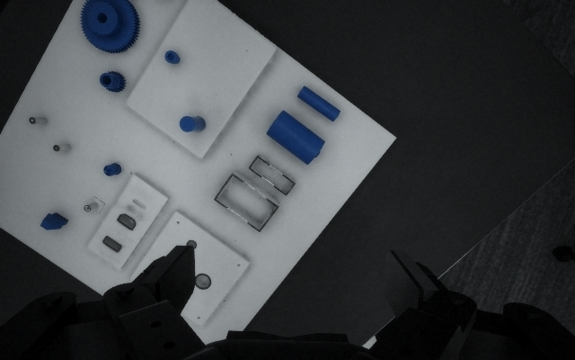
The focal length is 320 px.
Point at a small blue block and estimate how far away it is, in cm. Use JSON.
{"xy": [60, 221], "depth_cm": 39.2}
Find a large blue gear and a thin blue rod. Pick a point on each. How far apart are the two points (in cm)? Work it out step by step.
Large blue gear: pixel (119, 18), depth ≈ 34.3 cm
Thin blue rod: pixel (320, 103), depth ≈ 35.2 cm
Difference in the image plane ≈ 23.3 cm
Depth difference = 35.2 - 34.3 = 0.9 cm
Distance = √(difference in the image plane² + depth difference²) = √(23.3² + 0.9²) = 23.3 cm
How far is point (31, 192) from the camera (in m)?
0.40
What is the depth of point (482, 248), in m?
1.16
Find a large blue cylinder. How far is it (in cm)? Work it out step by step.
Pixel: (304, 145)
Opposite edges: (274, 121), (318, 154)
Span in the image = √((318 - 274)² + (154 - 121)²) = 55 px
Real span ≈ 5.9 cm
Distance = focal length · real span / span in the image = 320 · 5.9 / 55 = 34.3 cm
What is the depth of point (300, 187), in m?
0.39
